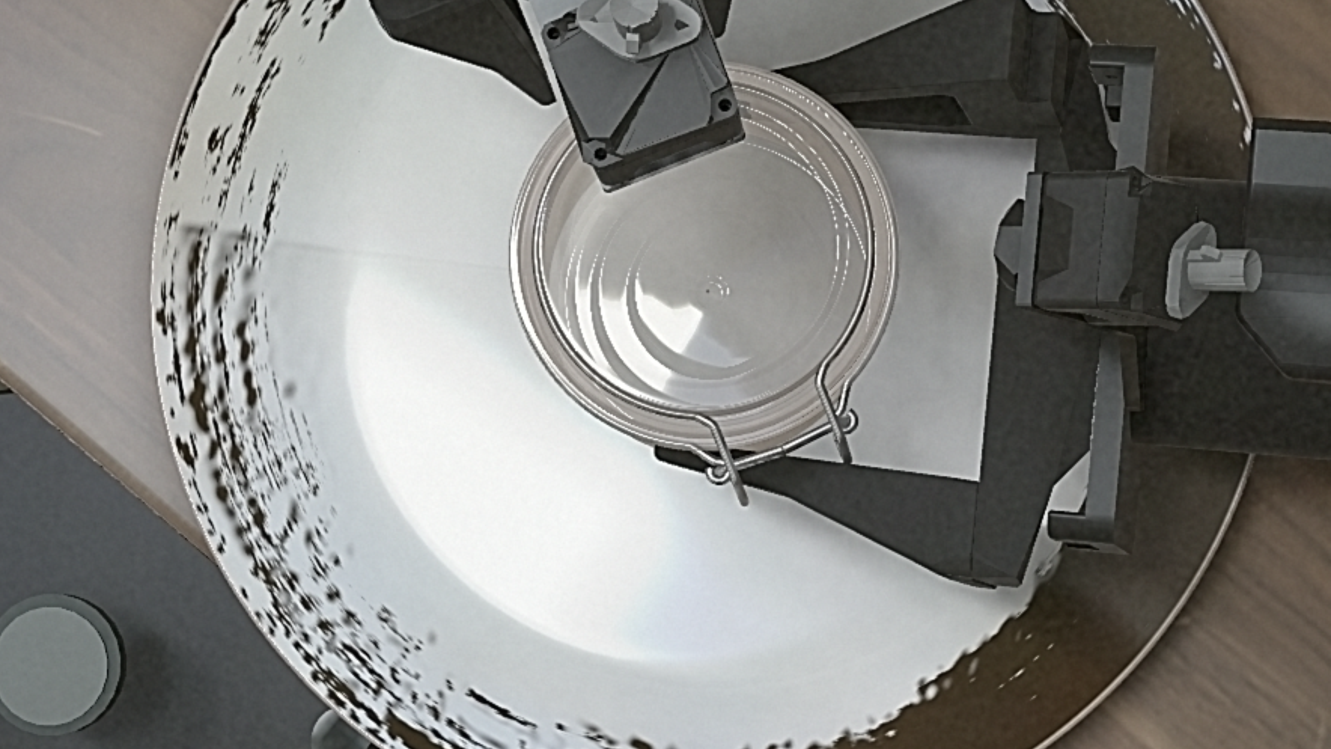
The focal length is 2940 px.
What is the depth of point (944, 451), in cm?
69.1
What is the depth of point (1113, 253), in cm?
52.0
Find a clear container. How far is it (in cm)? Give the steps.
Position in the image: (721, 299)
Edge pixels: (537, 155), (873, 355)
Apparent size = √((873 − 537)² + (355 − 155)²) = 391 px
Physical size ≈ 8.0 cm
Depth = focal length × physical size ÷ apparent size = 2940 × 8.0 ÷ 391 = 60.2 cm
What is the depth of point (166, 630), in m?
1.345
